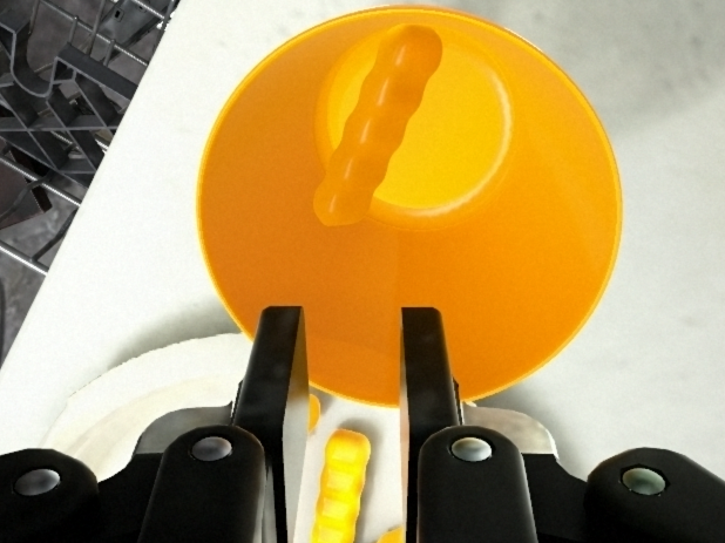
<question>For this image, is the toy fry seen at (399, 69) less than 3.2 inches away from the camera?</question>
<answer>No</answer>
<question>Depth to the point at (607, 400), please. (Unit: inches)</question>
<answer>10.7 inches</answer>
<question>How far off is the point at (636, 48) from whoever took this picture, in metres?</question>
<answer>0.232 metres</answer>
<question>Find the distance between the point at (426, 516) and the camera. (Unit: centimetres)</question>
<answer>9.6 centimetres</answer>
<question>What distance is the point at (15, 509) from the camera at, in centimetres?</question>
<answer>9.8 centimetres</answer>
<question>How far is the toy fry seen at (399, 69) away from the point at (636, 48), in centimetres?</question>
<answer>7.3 centimetres</answer>
